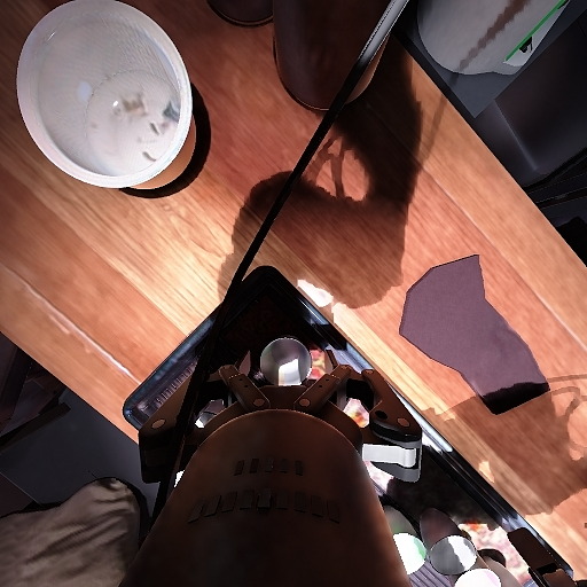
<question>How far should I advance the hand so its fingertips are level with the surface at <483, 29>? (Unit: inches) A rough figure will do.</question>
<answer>1 inch.</answer>
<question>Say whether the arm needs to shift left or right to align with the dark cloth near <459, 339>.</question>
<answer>Right.</answer>
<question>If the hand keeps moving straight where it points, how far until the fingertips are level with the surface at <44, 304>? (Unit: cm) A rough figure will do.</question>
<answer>6 centimeters.</answer>
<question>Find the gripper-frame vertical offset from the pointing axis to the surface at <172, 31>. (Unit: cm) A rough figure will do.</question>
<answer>Move the gripper 41 centimeters up.</answer>
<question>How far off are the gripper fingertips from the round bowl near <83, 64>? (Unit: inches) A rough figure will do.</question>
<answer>15 inches.</answer>
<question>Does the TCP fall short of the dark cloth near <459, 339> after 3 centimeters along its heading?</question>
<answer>Yep.</answer>
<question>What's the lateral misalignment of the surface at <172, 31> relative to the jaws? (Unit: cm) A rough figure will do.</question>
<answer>15 centimeters to the left.</answer>
